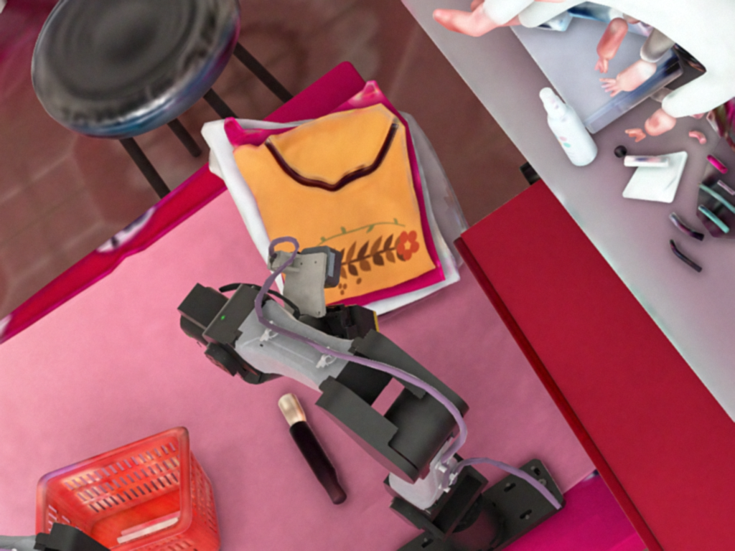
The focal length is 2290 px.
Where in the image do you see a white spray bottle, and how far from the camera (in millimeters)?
[575, 140], 2401 millimeters

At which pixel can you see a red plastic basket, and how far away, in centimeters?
(112, 520), 273.9 centimeters

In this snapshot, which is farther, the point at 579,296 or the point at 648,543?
the point at 579,296

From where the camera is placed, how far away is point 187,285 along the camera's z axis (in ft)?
9.452

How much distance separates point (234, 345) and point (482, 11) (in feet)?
1.536

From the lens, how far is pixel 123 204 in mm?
3747

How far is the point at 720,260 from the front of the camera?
230.6 cm

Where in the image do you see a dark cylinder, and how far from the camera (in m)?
(315, 464), 2.631 m

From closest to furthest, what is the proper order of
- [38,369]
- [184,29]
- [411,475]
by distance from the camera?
[411,475]
[38,369]
[184,29]

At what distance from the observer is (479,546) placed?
2480 mm

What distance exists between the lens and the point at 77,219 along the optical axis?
148.55 inches

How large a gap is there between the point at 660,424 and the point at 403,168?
51.9cm

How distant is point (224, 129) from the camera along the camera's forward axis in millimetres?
2782

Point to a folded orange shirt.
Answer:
(334, 205)

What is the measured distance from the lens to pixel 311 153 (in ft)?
9.039

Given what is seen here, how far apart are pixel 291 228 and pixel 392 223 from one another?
0.446ft

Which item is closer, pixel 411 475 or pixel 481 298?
pixel 411 475

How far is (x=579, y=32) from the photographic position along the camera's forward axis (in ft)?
8.161

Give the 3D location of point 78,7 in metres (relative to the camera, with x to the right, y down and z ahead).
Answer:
(-0.429, -0.398, 3.400)

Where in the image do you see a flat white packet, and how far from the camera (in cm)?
[652, 184], 238.2 cm

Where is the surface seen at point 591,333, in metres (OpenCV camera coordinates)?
(0.236, 0.062, 2.418)

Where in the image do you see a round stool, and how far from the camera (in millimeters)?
[93,69], 3323 millimeters

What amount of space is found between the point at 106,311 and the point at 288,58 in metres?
0.953
